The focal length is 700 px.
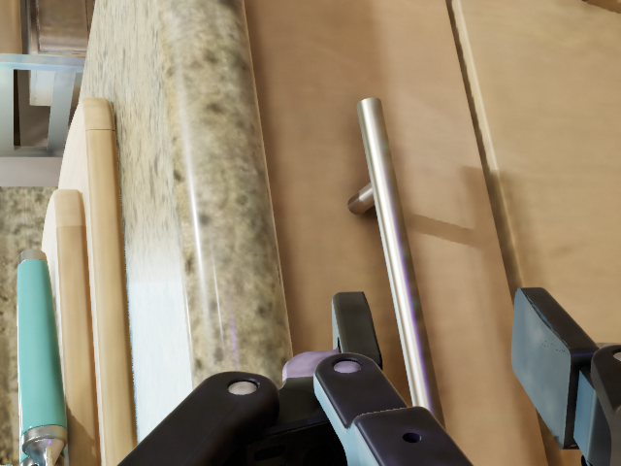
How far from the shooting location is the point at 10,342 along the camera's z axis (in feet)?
2.225

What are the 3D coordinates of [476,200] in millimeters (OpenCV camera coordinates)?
(80, -16, 339)

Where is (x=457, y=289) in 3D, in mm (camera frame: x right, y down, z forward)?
(67, 26, 319)

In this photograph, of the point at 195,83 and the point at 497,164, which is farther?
the point at 497,164

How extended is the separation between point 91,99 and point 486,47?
217mm

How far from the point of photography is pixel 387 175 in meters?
0.284

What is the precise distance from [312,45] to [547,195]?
13.8cm

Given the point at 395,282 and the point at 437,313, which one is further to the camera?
the point at 437,313

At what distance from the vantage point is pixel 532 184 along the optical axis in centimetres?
35.0

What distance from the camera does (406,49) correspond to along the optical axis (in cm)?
35.0

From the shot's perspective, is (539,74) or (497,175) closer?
(497,175)

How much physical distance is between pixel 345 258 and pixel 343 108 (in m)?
0.072

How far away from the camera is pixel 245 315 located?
0.245 metres

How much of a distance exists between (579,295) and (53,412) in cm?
26.5

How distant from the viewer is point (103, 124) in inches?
15.05

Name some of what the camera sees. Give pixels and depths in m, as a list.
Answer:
- wooden chopping board [92,132]: 0.379 m

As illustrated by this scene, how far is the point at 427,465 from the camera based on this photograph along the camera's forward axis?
3.51 inches

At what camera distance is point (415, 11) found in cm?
36.1
